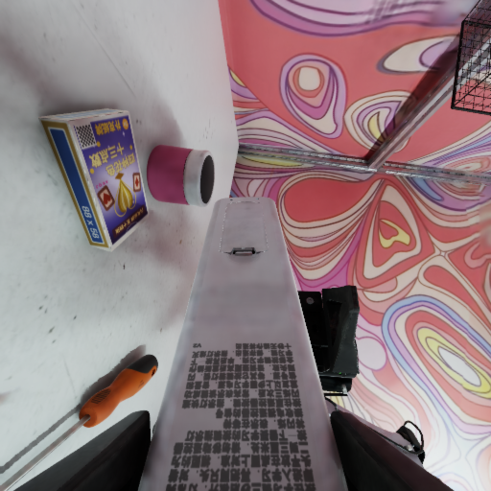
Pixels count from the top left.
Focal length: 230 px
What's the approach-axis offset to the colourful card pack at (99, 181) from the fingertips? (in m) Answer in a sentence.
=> Along the tool axis, the colourful card pack at (99, 181) sits beyond the tool tip by 0.091 m.
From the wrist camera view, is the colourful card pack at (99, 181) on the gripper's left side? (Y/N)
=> Y
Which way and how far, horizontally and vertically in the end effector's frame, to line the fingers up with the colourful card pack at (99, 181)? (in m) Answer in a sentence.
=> In the gripper's frame, pointing the fingers straight at the colourful card pack at (99, 181) calls for a shift of 0.095 m left and 0.091 m up.
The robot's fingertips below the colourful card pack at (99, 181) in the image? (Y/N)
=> Y.
